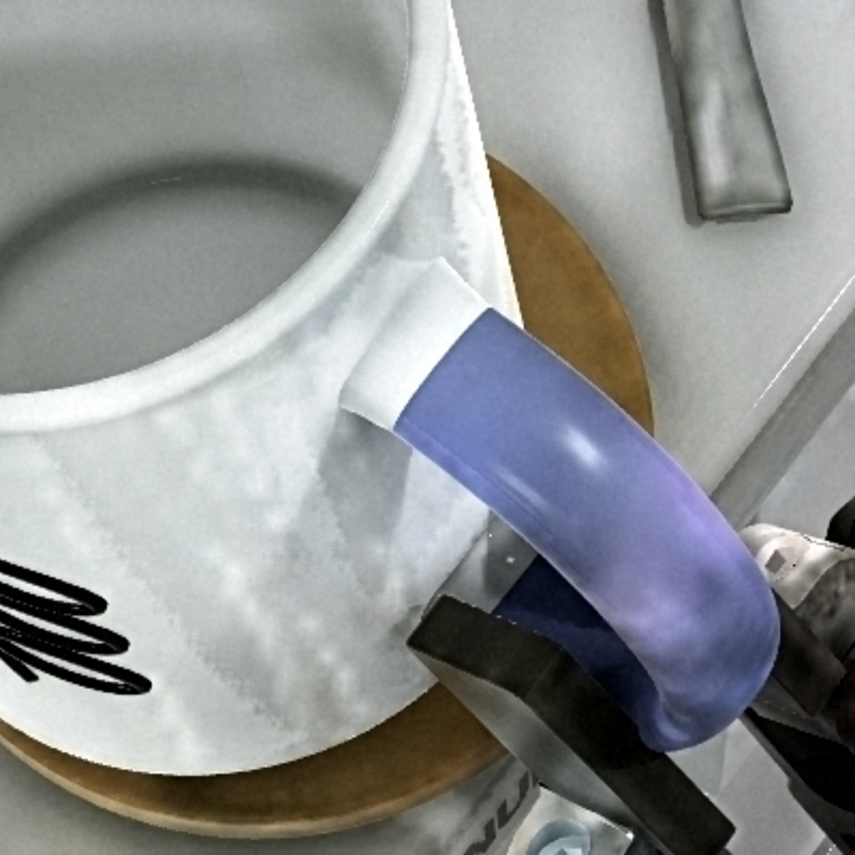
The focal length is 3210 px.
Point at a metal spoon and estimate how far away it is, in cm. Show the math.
Position in the image: (710, 54)
Edges: (682, 114), (764, 100)
Size in pixels = √((764 − 682)² + (114 − 100)²) = 83 px
Real size ≈ 1.1 cm
Depth = focal length × real size / size in pixels = 3210 × 1.1 / 83 = 42.5 cm
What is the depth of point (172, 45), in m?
0.370
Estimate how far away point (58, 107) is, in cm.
37.9
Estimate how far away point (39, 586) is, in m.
0.318
